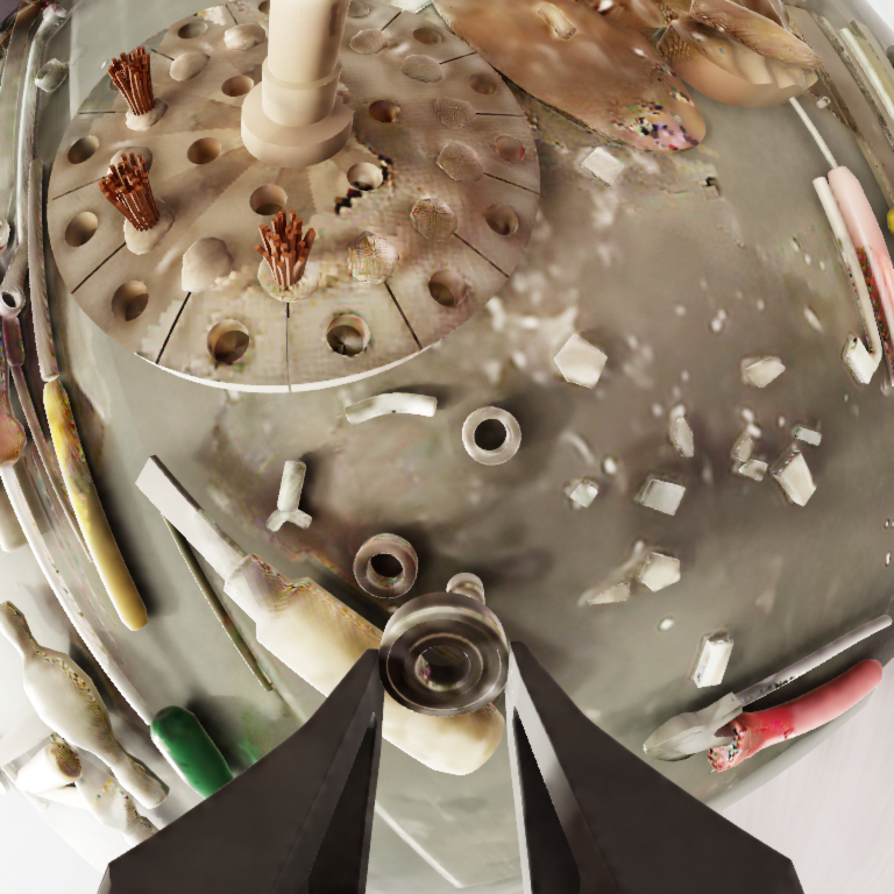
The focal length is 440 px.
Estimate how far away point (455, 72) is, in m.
0.099
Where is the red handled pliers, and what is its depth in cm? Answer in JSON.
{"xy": [821, 706], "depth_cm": 12.9}
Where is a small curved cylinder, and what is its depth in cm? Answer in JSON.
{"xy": [385, 403], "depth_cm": 12.3}
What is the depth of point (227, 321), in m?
0.084
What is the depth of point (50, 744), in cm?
11.8
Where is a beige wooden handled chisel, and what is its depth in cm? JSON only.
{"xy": [302, 628], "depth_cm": 11.1}
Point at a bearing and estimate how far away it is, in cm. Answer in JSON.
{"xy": [474, 690], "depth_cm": 9.2}
